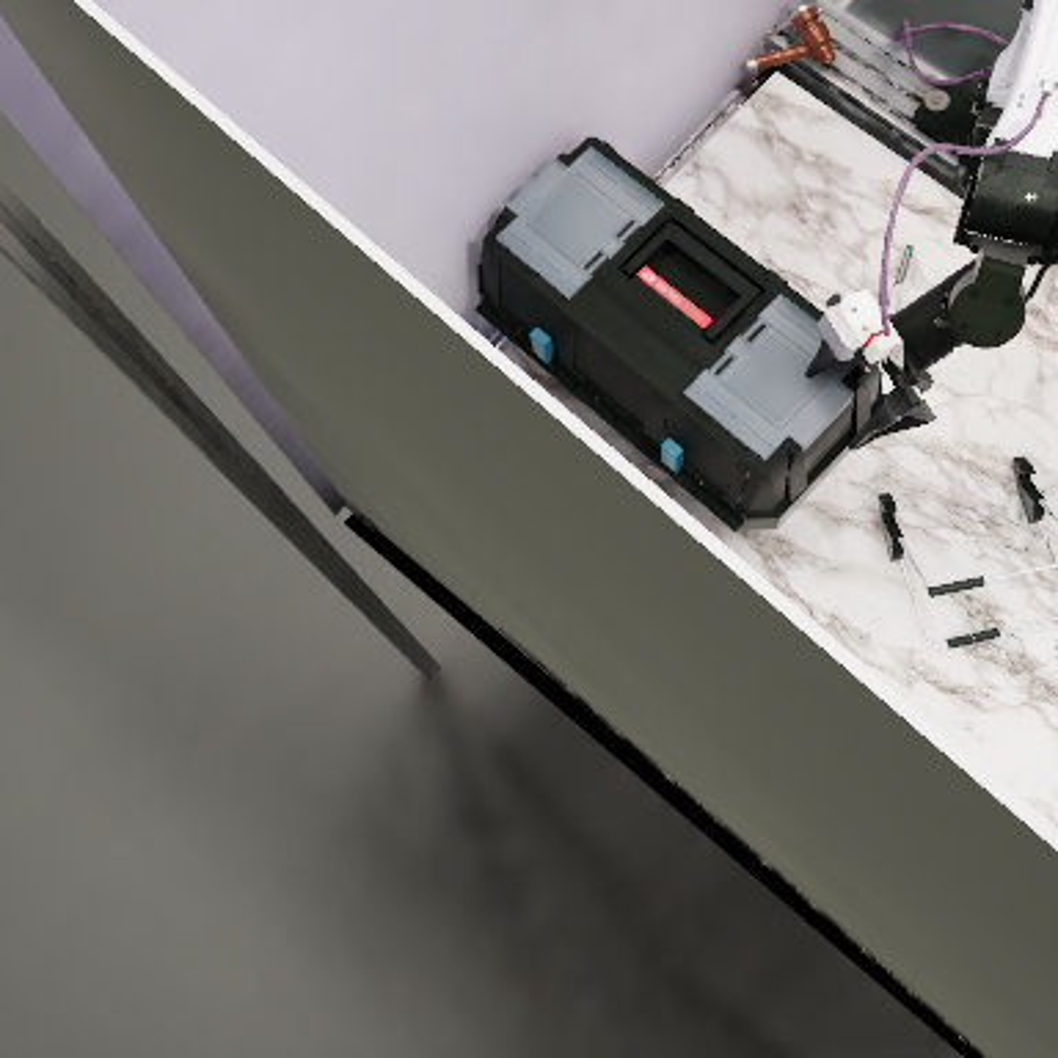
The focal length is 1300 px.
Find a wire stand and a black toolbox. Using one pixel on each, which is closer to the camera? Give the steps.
Wire stand: pixel (1029, 497), depth ≈ 137.5 cm
Black toolbox: pixel (725, 409), depth ≈ 124.7 cm
Depths: 124.7 < 137.5
Answer: black toolbox
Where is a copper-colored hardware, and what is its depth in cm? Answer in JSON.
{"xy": [814, 34], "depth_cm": 156.2}
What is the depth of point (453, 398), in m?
0.609
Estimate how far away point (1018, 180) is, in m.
1.063
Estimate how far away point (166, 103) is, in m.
0.584
